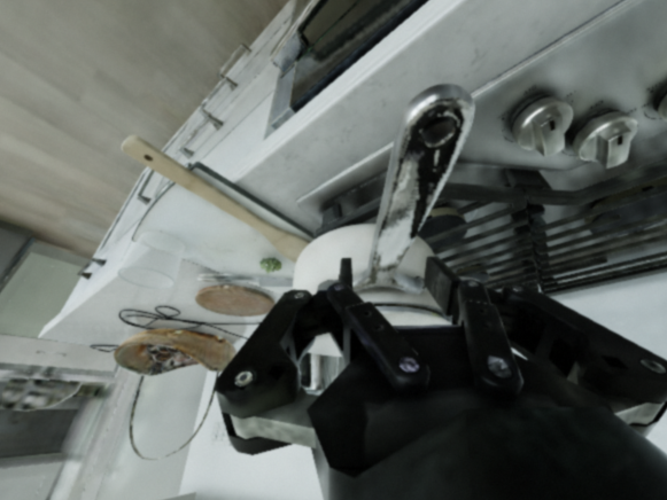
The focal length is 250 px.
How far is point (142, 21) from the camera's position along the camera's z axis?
3.057ft

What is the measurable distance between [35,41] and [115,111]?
0.902 feet

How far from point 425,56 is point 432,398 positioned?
24.9 cm

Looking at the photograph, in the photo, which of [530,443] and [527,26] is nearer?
[530,443]

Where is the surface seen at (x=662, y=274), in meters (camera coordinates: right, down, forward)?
(0.646, 0.048, 0.473)

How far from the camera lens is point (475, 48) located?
204 mm

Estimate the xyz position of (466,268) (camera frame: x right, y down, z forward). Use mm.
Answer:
(273, 39, 509)

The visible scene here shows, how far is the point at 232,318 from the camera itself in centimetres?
75.0

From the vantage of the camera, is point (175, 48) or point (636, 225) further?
point (175, 48)

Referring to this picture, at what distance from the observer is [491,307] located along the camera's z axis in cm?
9.7

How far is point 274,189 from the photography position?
332mm

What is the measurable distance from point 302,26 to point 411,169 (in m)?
0.41

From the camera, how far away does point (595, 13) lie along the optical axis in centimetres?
18.4

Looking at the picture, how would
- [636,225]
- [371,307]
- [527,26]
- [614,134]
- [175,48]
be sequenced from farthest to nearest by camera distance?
[175,48]
[636,225]
[614,134]
[527,26]
[371,307]

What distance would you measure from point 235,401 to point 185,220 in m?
0.36

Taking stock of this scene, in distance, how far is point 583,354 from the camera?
0.08 m

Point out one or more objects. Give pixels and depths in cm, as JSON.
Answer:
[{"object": "round trivet", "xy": [235, 304], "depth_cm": 63.3}, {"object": "hob grate", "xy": [537, 228], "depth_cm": 33.2}, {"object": "wooden basket", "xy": [191, 343], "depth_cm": 79.5}, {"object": "wooden spatula", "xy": [296, 245], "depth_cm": 41.1}]

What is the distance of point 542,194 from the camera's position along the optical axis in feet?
0.92
